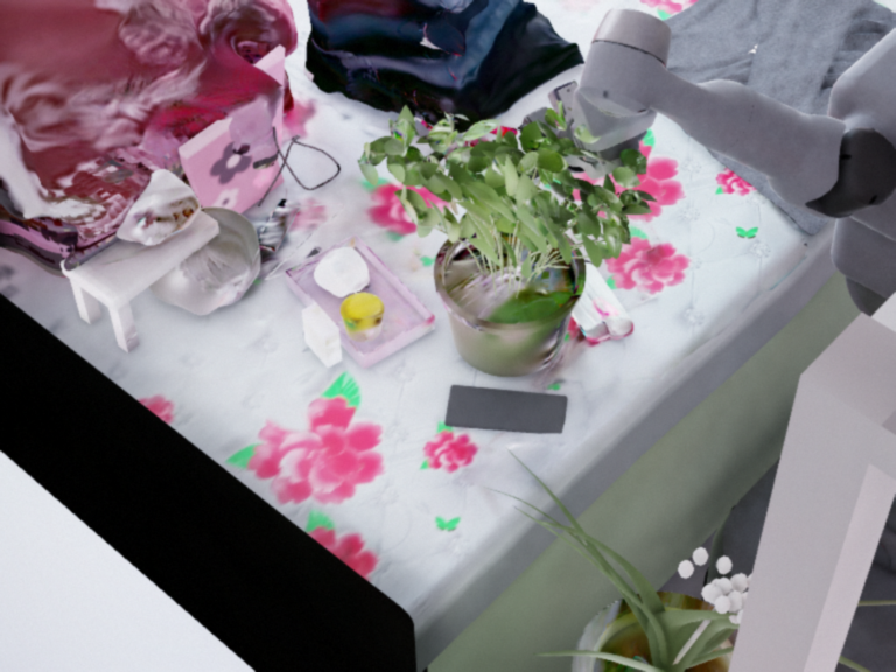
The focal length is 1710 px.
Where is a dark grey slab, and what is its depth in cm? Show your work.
Location: (547, 420)
Opposite edges: (448, 405), (565, 414)
Span in pixels = √((565 - 448)² + (414 - 405)²) = 117 px
True span ≈ 16.6 cm
Depth = focal length × true span / span in pixels = 1710 × 16.6 / 117 = 242.6 cm
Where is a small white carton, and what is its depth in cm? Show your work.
Location: (322, 341)
Opposite edges: (302, 312), (341, 358)
Span in pixels = √((341 - 302)² + (358 - 312)²) = 60 px
True span ≈ 8.9 cm
Depth = focal length × true span / span in pixels = 1710 × 8.9 / 60 = 253.7 cm
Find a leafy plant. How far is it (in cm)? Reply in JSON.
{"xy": [498, 273], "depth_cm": 241.3}
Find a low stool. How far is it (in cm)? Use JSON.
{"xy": [125, 268], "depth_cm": 243.7}
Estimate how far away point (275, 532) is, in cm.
251.8
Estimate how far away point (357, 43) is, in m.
2.733
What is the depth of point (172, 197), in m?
2.455
